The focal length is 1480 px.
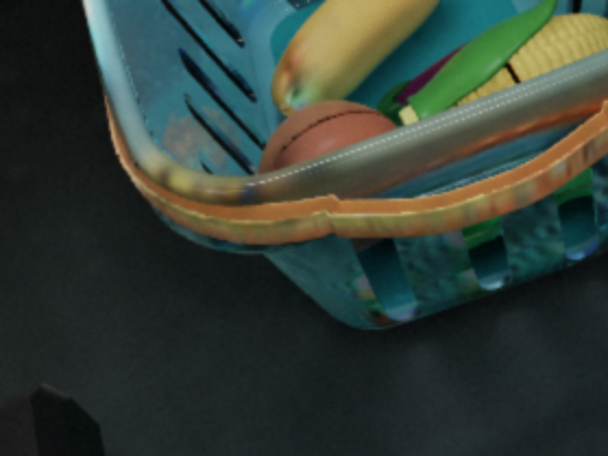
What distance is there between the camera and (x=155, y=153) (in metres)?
0.42

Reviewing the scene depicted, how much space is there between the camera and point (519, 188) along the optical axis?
1.275ft

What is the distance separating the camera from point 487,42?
49.9 cm

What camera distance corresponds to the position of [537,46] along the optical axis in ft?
1.61

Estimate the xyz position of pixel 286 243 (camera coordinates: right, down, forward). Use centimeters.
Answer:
(-0.5, 0.4, 41.7)

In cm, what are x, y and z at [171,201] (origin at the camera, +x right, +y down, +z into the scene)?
(-3.7, -0.7, 41.3)

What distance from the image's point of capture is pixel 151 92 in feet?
1.51

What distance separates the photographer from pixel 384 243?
1.774 ft

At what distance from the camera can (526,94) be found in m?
0.40

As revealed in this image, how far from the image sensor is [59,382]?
21.48 inches

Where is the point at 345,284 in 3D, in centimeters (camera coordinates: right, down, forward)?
(1.3, 1.8, 47.7)

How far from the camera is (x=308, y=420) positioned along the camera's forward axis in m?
0.51
